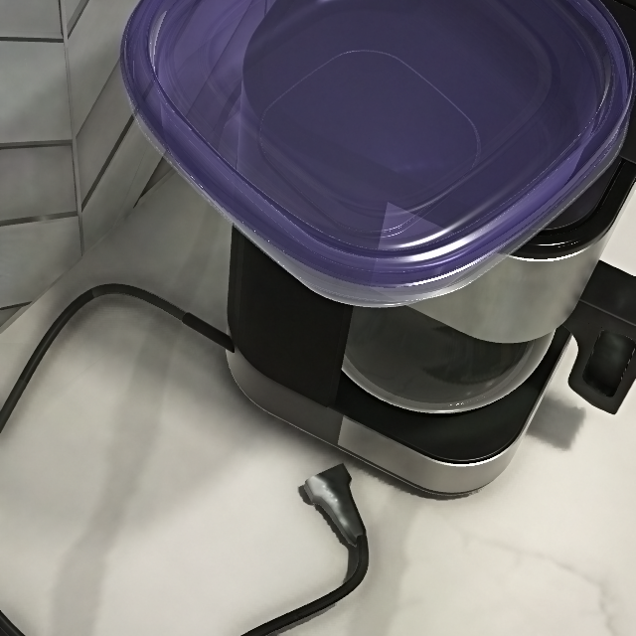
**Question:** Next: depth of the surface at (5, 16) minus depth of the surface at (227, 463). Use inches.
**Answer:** -6.6 inches

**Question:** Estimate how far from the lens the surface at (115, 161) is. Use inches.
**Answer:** 37.0 inches

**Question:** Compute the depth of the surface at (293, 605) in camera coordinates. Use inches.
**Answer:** 35.2 inches

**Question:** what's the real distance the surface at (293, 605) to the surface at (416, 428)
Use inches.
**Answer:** 4.2 inches

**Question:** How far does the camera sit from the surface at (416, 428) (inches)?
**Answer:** 35.2 inches

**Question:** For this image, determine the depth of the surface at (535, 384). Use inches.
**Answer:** 35.9 inches

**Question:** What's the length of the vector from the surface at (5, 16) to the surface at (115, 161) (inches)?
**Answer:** 7.3 inches

